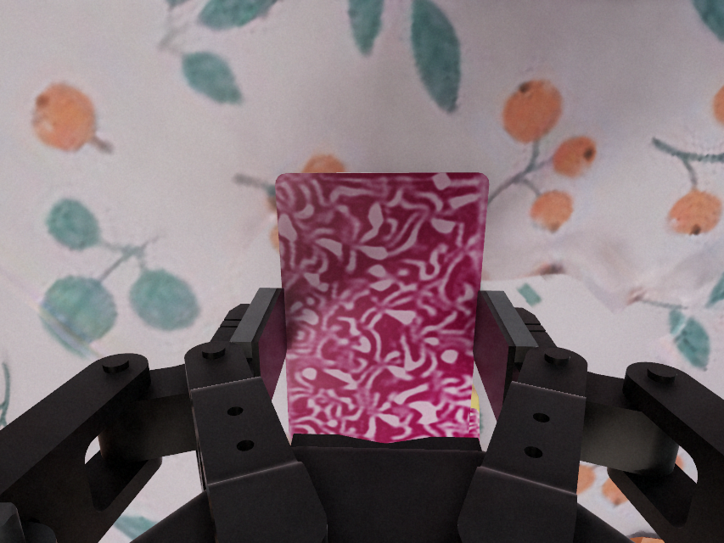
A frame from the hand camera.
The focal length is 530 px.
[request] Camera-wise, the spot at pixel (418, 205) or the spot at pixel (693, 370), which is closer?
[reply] the spot at pixel (418, 205)
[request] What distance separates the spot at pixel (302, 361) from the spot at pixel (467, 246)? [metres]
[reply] 0.060m
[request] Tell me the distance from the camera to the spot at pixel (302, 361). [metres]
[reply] 0.161m
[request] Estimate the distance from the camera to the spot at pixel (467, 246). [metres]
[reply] 0.147m
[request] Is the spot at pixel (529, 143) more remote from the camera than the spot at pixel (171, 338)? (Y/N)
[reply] N
